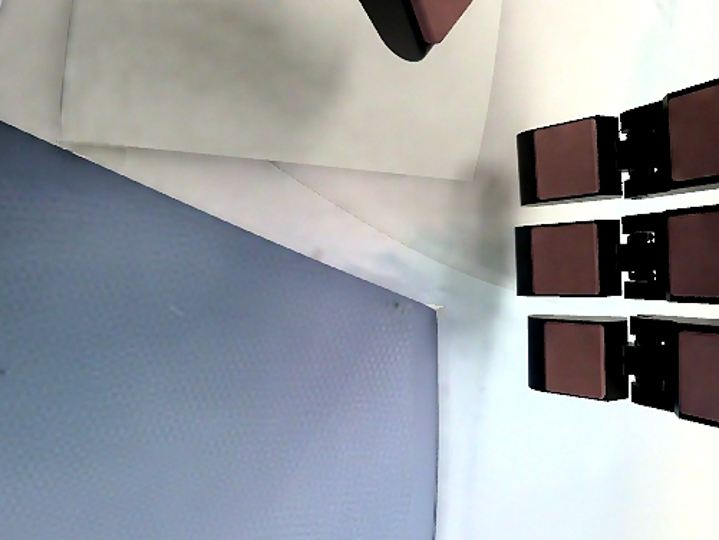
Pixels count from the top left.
> Estimate the distance between the camera and pixel (x=564, y=302). Tell me briefly.
It's roughly 20.2 centimetres from the lens.
> Tell me whether pixel (x=303, y=296) is closer to the camera than pixel (x=55, y=76). Reply YES or NO.
NO.
> How far off is pixel (x=203, y=211) from whoever took this picture? Tell me briefly.
Around 15.1 centimetres.
> Does the camera see pixel (x=33, y=65) from a shorter distance than pixel (x=458, y=358)? Reply YES or NO.
YES.
> What is the distance between pixel (x=458, y=358) and pixel (x=33, y=65), measured point to point? Tell me briefly.
Looks like 18.4 centimetres.
